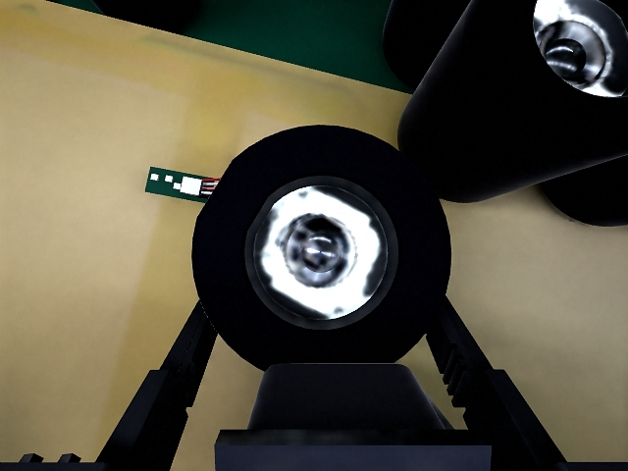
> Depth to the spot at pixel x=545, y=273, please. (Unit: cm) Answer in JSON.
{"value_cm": 20.2}
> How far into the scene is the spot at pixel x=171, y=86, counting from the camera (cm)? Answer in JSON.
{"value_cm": 21.0}
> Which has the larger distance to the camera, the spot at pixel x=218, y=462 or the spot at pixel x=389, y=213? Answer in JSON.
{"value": "spot at pixel x=389, y=213"}
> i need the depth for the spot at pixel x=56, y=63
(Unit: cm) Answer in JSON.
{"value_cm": 21.1}
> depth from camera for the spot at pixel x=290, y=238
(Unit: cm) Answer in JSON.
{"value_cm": 11.3}
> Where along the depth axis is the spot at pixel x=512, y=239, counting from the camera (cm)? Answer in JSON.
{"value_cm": 20.3}
